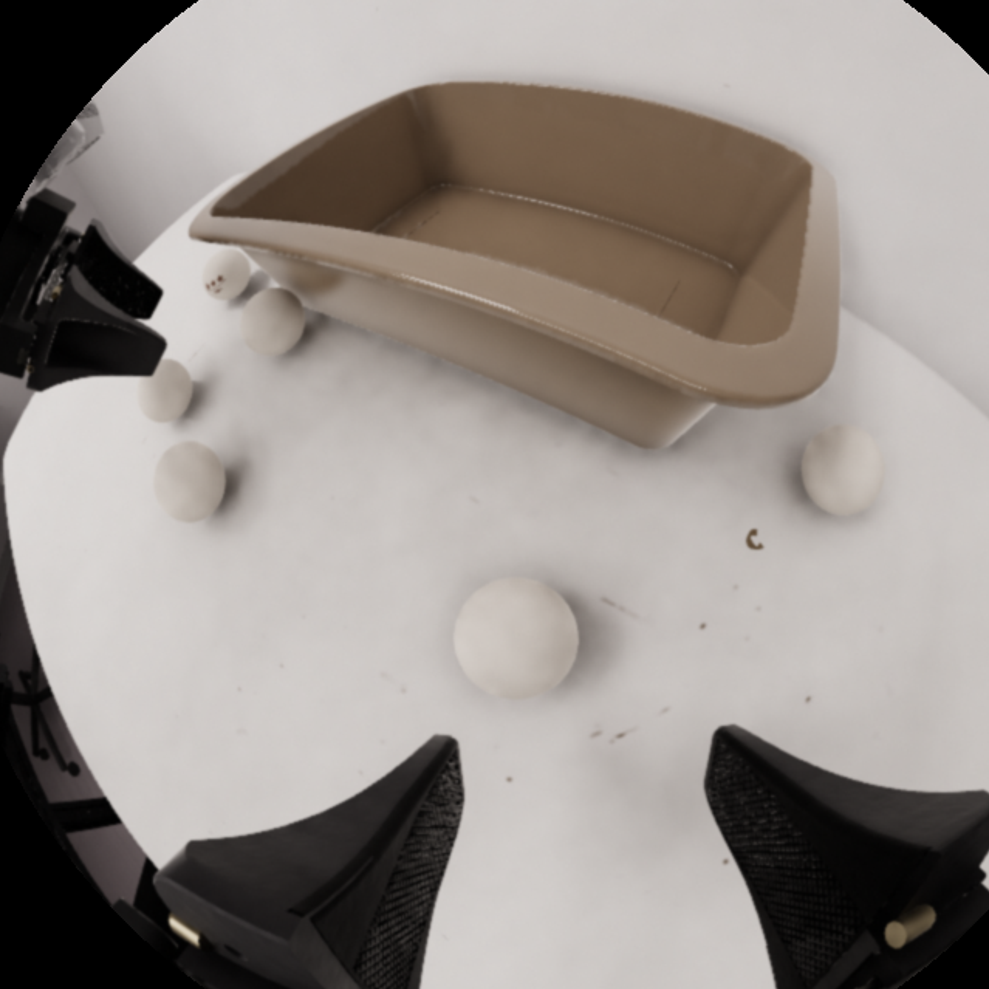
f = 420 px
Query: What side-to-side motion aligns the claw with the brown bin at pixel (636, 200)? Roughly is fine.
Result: Right: 5 cm
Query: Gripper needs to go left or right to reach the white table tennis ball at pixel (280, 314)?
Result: Left
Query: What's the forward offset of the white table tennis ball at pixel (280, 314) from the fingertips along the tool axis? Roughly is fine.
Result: 9 cm
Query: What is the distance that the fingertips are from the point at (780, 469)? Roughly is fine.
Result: 15 cm
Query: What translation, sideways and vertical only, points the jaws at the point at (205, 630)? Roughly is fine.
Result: Left: 18 cm / up: 0 cm
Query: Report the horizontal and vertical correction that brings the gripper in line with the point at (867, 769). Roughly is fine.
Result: Right: 13 cm / down: 6 cm
